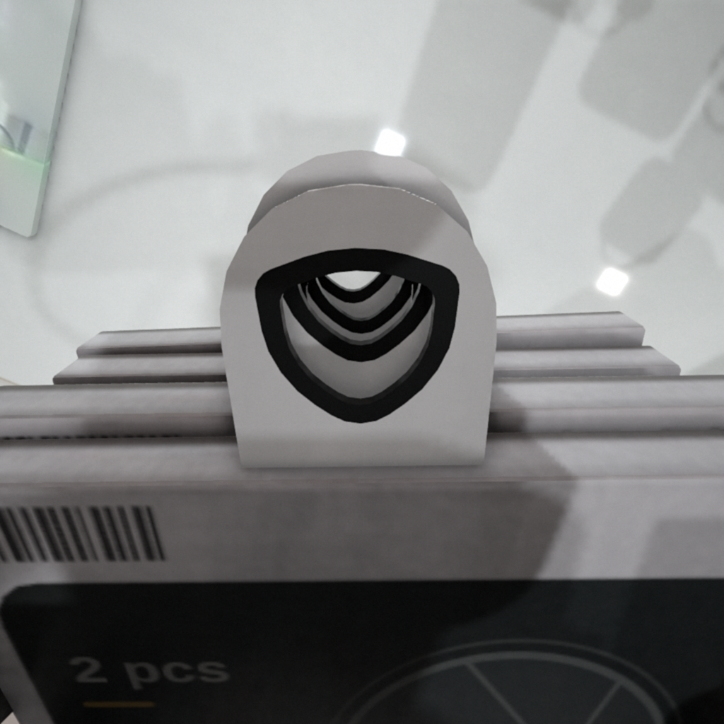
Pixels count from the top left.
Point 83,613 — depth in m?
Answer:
0.05 metres.
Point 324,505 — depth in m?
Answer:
0.04 metres.
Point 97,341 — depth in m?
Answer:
0.08 metres.
